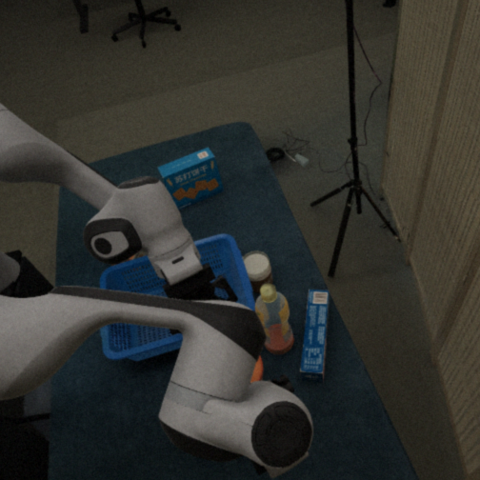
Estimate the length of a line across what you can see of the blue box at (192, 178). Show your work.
Actual size ≈ 14.5 cm
Edges: (183, 156), (201, 200)
Apparent size = √((201 − 183)² + (200 − 156)²) = 48 px
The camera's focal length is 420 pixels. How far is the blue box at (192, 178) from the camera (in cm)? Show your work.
Depth = focal length × actual size / apparent size = 420 × 14.5 / 48 = 126.9 cm
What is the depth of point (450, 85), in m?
1.271
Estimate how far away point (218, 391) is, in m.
0.477
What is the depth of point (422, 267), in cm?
174.0
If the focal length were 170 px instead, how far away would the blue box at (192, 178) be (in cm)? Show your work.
Depth = focal length × actual size / apparent size = 170 × 14.5 / 48 = 51.4 cm
